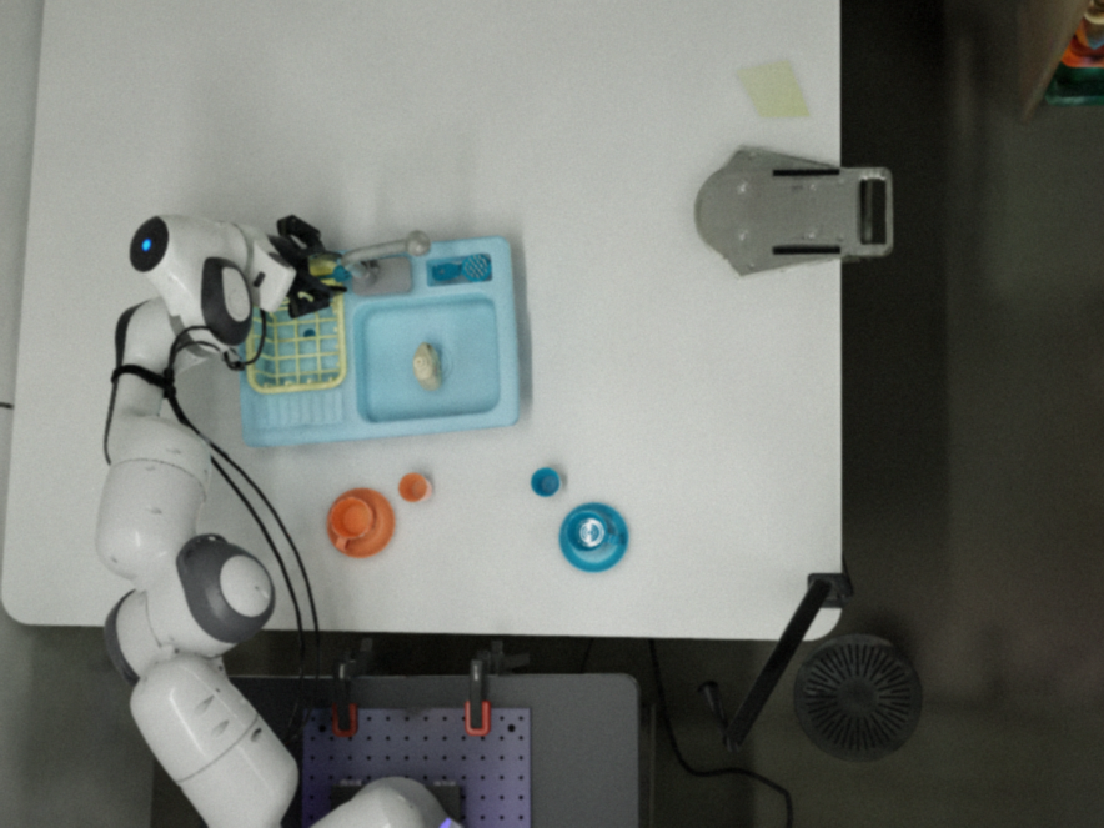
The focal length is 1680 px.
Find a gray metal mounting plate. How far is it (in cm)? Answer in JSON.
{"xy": [803, 205], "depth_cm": 238.1}
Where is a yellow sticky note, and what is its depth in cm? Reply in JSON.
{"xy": [769, 85], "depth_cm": 242.9}
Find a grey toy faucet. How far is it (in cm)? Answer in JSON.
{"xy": [386, 281], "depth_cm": 232.8}
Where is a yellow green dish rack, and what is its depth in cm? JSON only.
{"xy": [340, 347], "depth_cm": 232.8}
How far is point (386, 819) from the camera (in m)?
1.815
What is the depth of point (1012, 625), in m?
2.927
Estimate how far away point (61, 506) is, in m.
2.445
